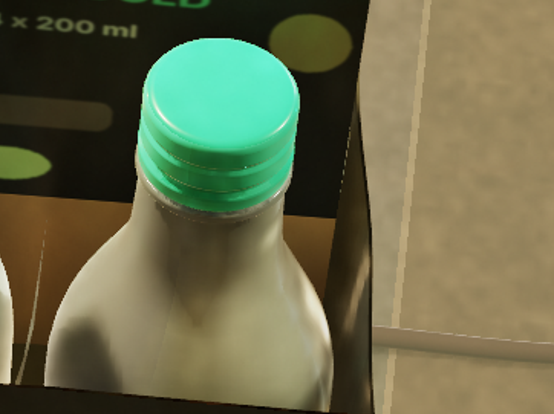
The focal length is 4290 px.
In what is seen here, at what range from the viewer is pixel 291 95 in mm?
691

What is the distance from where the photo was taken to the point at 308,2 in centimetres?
71.1

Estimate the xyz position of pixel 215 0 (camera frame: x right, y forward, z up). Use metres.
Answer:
(-0.010, 0.712, 0.034)

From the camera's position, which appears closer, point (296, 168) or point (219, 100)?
point (219, 100)

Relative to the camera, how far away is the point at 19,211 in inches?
29.75

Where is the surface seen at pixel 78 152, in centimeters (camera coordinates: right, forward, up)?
(-3.4, 74.3, 1.0)

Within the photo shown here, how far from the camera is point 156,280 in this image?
71.0 centimetres

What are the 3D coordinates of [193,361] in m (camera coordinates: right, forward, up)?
(-0.014, 0.714, -0.026)

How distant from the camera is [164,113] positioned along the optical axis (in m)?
0.69

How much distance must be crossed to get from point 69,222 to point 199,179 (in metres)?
0.07

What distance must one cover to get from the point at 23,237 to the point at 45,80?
1.62 inches

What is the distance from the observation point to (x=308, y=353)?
72.7 centimetres

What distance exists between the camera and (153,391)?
2.354 feet

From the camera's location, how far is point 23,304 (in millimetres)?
775

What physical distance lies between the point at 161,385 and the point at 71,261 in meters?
0.06

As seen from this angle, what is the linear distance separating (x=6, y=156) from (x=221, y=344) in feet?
0.19

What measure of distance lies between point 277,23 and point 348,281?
0.256 ft

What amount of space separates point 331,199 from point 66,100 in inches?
2.01

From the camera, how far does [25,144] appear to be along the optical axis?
743 millimetres
